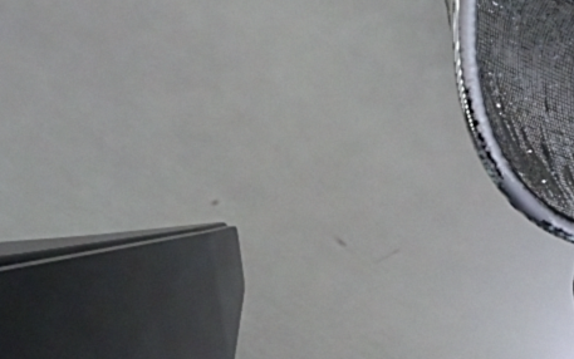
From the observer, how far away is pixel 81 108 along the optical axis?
256mm

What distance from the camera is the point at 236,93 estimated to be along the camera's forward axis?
0.27 metres

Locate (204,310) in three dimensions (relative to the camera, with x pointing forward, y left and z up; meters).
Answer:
(0.083, 0.008, -0.013)

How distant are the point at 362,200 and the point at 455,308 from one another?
0.09m

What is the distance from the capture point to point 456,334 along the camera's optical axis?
388 millimetres

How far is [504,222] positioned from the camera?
0.35 meters

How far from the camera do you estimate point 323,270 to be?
33.2 cm

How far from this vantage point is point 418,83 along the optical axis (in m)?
0.29

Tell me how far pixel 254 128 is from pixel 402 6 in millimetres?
65

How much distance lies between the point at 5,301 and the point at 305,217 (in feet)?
0.89

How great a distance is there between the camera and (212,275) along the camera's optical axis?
0.09 m

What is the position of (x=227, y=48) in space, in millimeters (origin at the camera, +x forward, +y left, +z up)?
(259, 18, 42)

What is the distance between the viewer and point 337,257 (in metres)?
0.33

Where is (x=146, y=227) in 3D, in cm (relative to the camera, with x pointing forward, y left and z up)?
(29.1, 4.9, -1.7)

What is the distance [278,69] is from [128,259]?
215 millimetres

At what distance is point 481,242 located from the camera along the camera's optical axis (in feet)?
1.16
